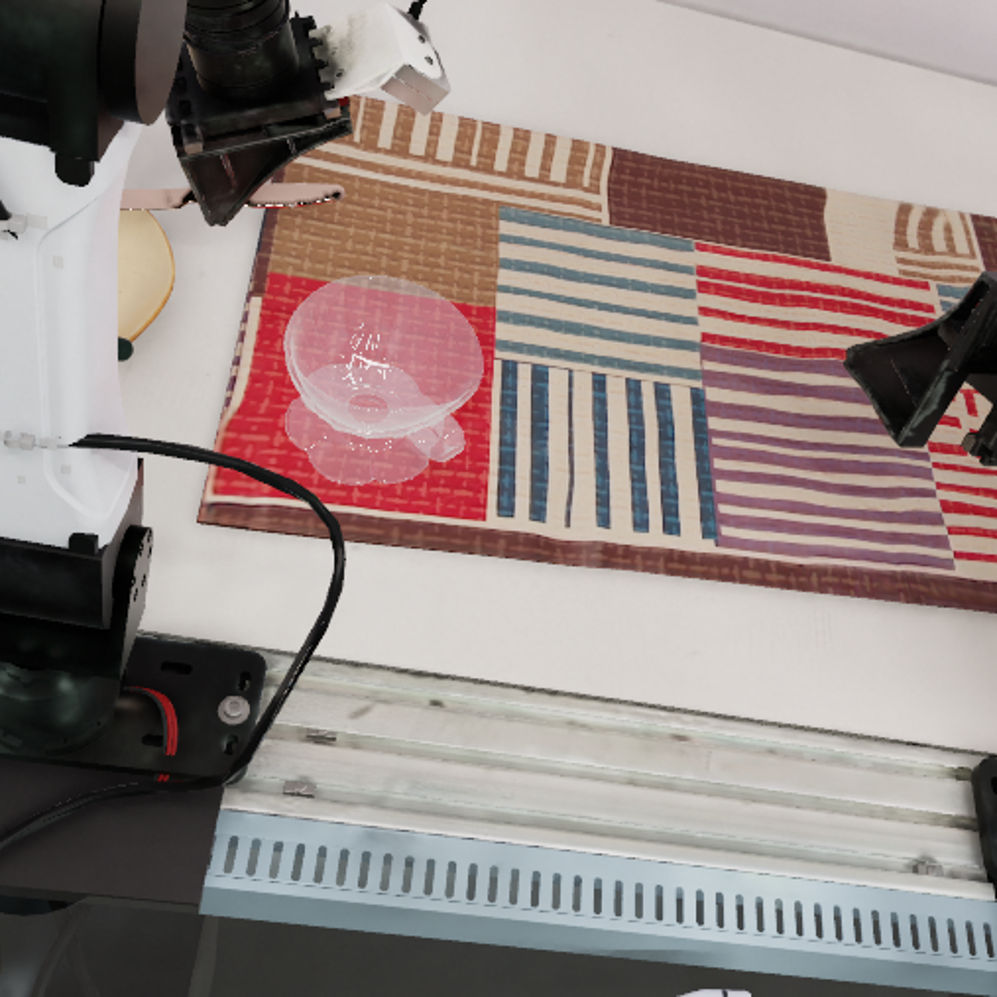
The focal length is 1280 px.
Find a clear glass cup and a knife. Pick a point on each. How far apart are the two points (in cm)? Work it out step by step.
Clear glass cup: at (380, 356), depth ≈ 80.0 cm
Knife: at (266, 199), depth ≈ 80.7 cm
Offset in the image plane ≈ 12.3 cm
Depth offset = 80.7 - 80.0 = 0.7 cm
Straight-line distance = √(offset in the image plane² + depth offset²) = √(12.3² + 0.7²) = 12.3 cm
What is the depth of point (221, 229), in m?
0.876
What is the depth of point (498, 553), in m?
0.777
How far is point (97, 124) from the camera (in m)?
0.401
